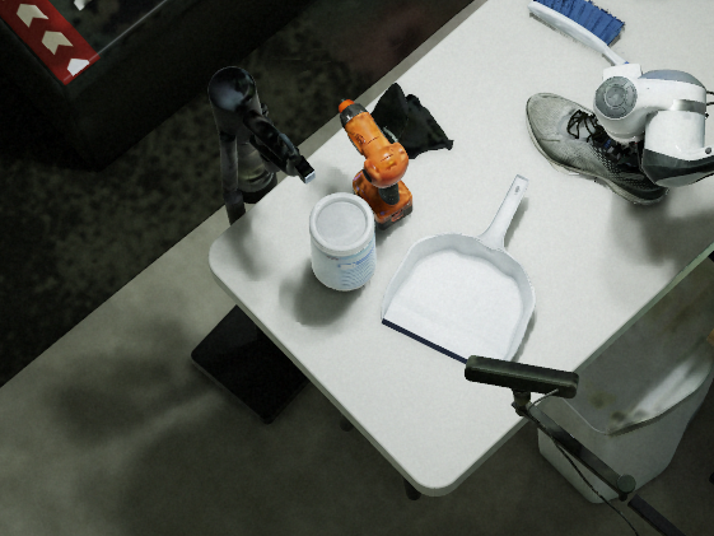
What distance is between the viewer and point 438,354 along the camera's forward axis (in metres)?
4.47

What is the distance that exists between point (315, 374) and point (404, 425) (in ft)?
0.59

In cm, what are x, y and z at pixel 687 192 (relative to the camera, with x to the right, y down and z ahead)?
(58.0, -13.2, 454.9)

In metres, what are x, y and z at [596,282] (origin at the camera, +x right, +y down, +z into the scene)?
(0.415, 0.024, 4.500)

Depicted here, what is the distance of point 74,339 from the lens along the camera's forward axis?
5.42 metres

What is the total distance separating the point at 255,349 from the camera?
5.34 meters

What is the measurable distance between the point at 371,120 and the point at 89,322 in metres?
1.27

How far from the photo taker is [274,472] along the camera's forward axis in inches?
208.89

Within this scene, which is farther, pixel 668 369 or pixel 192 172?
pixel 192 172

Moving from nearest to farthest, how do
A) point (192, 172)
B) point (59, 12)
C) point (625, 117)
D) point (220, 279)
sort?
point (625, 117)
point (220, 279)
point (59, 12)
point (192, 172)

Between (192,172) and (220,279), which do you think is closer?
(220,279)

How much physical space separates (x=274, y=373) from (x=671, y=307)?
95.0 centimetres

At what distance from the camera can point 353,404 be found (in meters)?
4.44

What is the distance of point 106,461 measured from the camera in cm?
532.6

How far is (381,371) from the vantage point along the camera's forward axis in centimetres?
446.0

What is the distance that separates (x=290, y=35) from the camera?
18.437 ft

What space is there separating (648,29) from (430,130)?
1.433 ft
